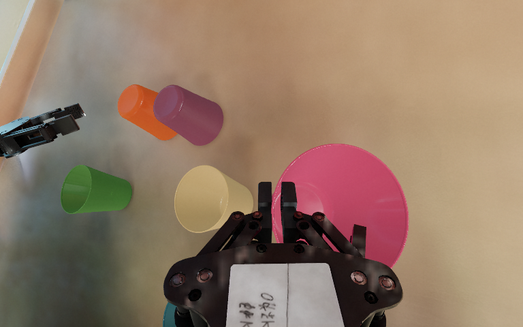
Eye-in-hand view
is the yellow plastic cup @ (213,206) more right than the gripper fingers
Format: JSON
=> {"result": false}
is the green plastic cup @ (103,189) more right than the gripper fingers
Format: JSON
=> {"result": false}
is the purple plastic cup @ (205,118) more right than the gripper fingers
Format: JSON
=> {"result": false}
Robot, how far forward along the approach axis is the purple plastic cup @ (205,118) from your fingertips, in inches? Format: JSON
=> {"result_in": 9.6}
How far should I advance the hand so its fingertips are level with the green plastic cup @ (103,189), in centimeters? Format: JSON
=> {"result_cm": 20.2}
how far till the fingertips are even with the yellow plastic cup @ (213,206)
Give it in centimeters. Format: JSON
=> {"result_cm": 15.7}
